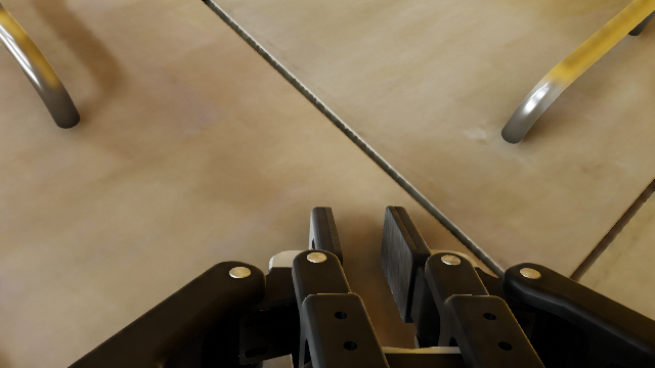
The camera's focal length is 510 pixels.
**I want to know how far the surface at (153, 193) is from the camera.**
17.9 centimetres

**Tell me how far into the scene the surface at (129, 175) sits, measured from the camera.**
18.2 centimetres

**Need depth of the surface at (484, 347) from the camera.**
9.0 centimetres

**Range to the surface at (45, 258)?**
16.4 centimetres

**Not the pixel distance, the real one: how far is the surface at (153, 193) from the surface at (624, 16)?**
19.8 centimetres

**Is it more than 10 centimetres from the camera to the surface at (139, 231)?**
Yes

